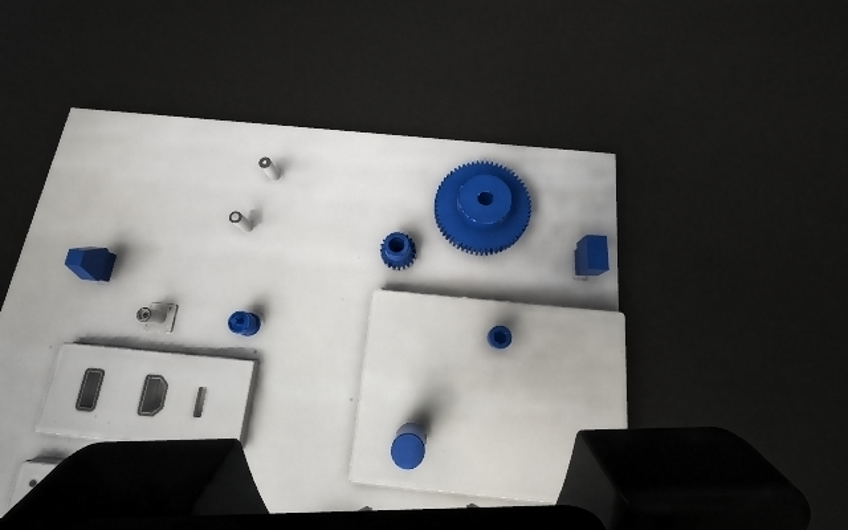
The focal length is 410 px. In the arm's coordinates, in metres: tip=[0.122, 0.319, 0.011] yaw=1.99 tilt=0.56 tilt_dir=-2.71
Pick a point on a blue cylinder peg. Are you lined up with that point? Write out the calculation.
Blue cylinder peg: pixel (403, 445)
Spot straight below the gripper: (421, 463)
Offset right in the picture ≈ -0.008 m
Offset up in the picture ≈ 0.016 m
Picture right, in the arm's axes = (cos(yaw), sin(yaw)) = (cos(1.99), sin(1.99)) = (-0.407, 0.913)
Picture up, in the arm's axes = (-sin(yaw), cos(yaw)) = (-0.913, -0.407)
Move = offset right · picture right + offset up · picture up = -0.008 · (-0.407, 0.913) + 0.016 · (-0.913, -0.407) = (-0.011, -0.014) m
Goal = tip + move = (0.122, 0.319) + (-0.011, -0.014) = (0.111, 0.305) m
Length of the move = √((-0.011)² + (-0.014)²) = 0.018 m
Lined up (within 0.02 m)? 0.018 < 0.02, so yes
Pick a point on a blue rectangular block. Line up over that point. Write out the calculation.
Blue rectangular block: pixel (586, 256)
Spot straight below the gripper: (421, 463)
Offset right in the picture ≈ 0.099 m
Offset up in the picture ≈ 0.111 m
Picture right, in the arm's axes = (cos(yaw), sin(yaw)) = (cos(1.99), sin(1.99)) = (-0.407, 0.913)
Picture up, in the arm's axes = (-sin(yaw), cos(yaw)) = (-0.913, -0.407)
Move = offset right · picture right + offset up · picture up = 0.099 · (-0.407, 0.913) + 0.111 · (-0.913, -0.407) = (-0.142, 0.045) m
Goal = tip + move = (0.122, 0.319) + (-0.142, 0.045) = (-0.020, 0.364) m
Length of the move = √((-0.142)² + 0.045²) = 0.149 m
Lined up to begin with (within 0.02 m)? 0.149 ≥ 0.02, so no
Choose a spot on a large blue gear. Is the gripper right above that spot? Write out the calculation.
Large blue gear: pixel (501, 213)
Spot straight below the gripper: (421, 463)
Offset right in the picture ≈ 0.052 m
Offset up in the picture ≈ 0.141 m
Picture right, in the arm's axes = (cos(yaw), sin(yaw)) = (cos(1.99), sin(1.99)) = (-0.407, 0.913)
Picture up, in the arm's axes = (-sin(yaw), cos(yaw)) = (-0.913, -0.407)
Move = offset right · picture right + offset up · picture up = 0.052 · (-0.407, 0.913) + 0.141 · (-0.913, -0.407) = (-0.150, -0.010) m
Goal = tip + move = (0.122, 0.319) + (-0.150, -0.010) = (-0.028, 0.309) m
Length of the move = √((-0.150)² + (-0.010)²) = 0.150 m
Lined up (within 0.02 m)? 0.150 ≥ 0.02, so no
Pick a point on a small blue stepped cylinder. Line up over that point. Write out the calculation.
Small blue stepped cylinder: pixel (249, 319)
Spot straight below the gripper: (421, 463)
Offset right in the picture ≈ -0.099 m
Offset up in the picture ≈ 0.080 m
Picture right, in the arm's axes = (cos(yaw), sin(yaw)) = (cos(1.99), sin(1.99)) = (-0.407, 0.913)
Picture up, in the arm's axes = (-sin(yaw), cos(yaw)) = (-0.913, -0.407)
Move = offset right · picture right + offset up · picture up = -0.099 · (-0.407, 0.913) + 0.080 · (-0.913, -0.407) = (-0.033, -0.123) m
Goal = tip + move = (0.122, 0.319) + (-0.033, -0.123) = (0.089, 0.196) m
Length of the move = √((-0.033)² + (-0.123)²) = 0.127 m
Lined up to begin with (within 0.02 m)? 0.127 ≥ 0.02, so no
